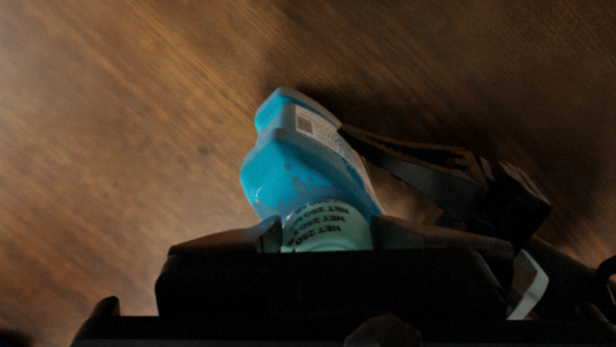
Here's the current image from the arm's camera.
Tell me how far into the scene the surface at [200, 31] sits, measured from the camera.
Approx. 0.310 meters.
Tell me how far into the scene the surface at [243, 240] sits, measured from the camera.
Approx. 0.120 meters.
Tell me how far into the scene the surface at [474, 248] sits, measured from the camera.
Approx. 0.116 meters.
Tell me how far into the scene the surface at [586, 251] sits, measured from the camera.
Approx. 0.356 meters.
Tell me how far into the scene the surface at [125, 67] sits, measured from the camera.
Approx. 0.319 meters.
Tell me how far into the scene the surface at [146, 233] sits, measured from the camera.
Approx. 0.360 meters.
